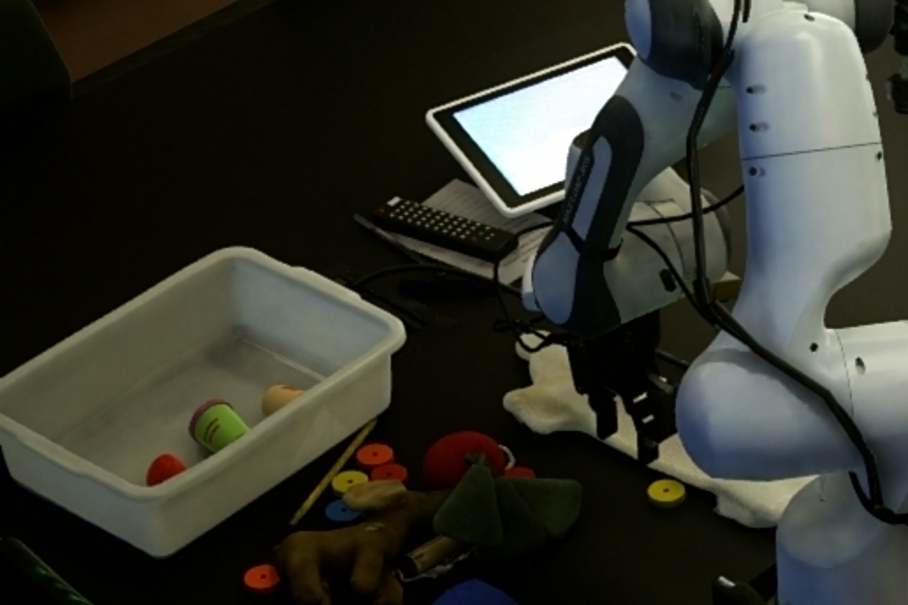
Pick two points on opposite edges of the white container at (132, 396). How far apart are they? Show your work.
Real size ≈ 36.9 cm
Opposite edges: (41, 497), (351, 290)
Apparent size = √((351 − 41)² + (497 − 290)²) = 373 px
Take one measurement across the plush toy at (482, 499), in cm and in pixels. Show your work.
Real size ≈ 15.2 cm
Opposite edges: (422, 468), (560, 539)
Apparent size = √((560 − 422)² + (539 − 468)²) = 155 px
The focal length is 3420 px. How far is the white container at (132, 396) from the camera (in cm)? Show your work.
Distance = focal length × real size ÷ apparent size = 3420 × 36.9 ÷ 373 = 338.3 cm
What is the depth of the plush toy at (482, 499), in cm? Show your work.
Distance = focal length × real size ÷ apparent size = 3420 × 15.2 ÷ 155 = 335.4 cm
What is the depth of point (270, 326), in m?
3.555
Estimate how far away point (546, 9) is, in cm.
419.9
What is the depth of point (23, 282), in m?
3.691
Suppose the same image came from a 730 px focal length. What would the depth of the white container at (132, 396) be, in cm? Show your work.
Distance = focal length × real size ÷ apparent size = 730 × 36.9 ÷ 373 = 72.2 cm
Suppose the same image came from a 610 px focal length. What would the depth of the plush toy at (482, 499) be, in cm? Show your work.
Distance = focal length × real size ÷ apparent size = 610 × 15.2 ÷ 155 = 59.8 cm
